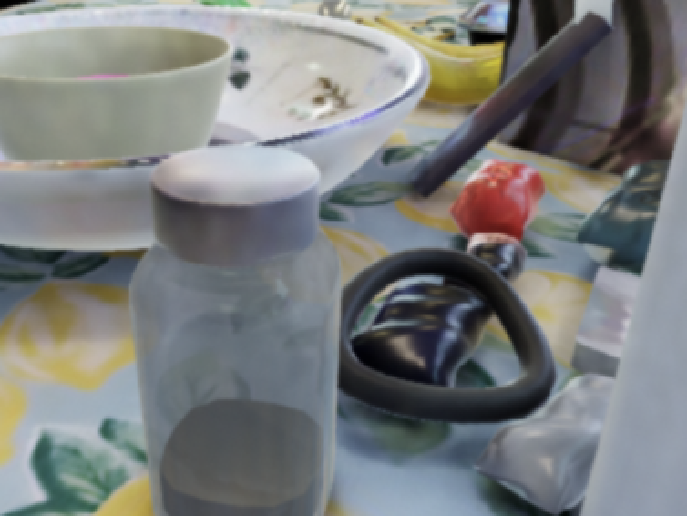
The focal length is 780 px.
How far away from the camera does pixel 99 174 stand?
28.2 cm

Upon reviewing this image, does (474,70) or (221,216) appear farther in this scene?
(474,70)

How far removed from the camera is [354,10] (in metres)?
0.969

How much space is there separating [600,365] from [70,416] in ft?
0.628

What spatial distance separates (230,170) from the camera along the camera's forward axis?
188mm

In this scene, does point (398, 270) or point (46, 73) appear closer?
point (398, 270)

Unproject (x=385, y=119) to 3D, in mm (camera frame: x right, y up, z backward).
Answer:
(18, 60, -351)

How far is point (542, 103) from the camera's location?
1.655 ft

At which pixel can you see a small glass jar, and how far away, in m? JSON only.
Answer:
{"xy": [234, 363], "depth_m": 0.181}

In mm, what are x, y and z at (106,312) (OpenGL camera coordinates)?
(-101, -23, -326)

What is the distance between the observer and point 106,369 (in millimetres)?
289

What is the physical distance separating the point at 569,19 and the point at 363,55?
120mm

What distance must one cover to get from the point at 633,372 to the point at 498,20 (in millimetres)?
539

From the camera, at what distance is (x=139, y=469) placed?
241 mm

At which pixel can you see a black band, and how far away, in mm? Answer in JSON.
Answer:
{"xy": [498, 288], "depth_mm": 302}

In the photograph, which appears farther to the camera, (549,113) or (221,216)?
(549,113)

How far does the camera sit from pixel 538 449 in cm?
23.1

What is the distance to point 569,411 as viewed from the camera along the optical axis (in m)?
0.244

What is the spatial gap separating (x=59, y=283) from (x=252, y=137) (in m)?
0.186
